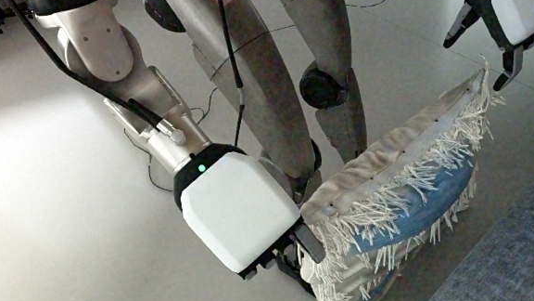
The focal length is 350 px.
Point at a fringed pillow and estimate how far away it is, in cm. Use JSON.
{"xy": [410, 179], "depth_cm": 47.2}
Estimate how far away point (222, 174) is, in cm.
30.5
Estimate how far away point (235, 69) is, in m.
0.381
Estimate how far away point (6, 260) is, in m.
1.151
